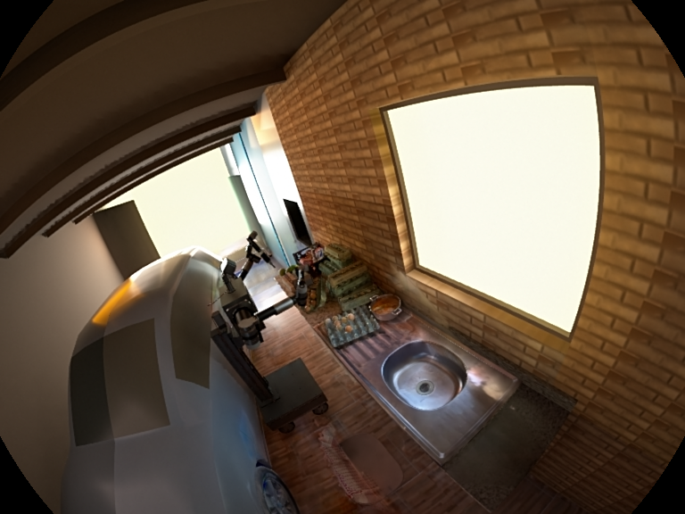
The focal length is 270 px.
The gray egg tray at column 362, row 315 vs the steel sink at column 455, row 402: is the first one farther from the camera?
Yes
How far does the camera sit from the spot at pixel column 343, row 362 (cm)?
Approximately 139.9 centimeters
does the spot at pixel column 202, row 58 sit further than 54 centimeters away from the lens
Yes
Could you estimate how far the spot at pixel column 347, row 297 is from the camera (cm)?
Approximately 181.8 centimeters
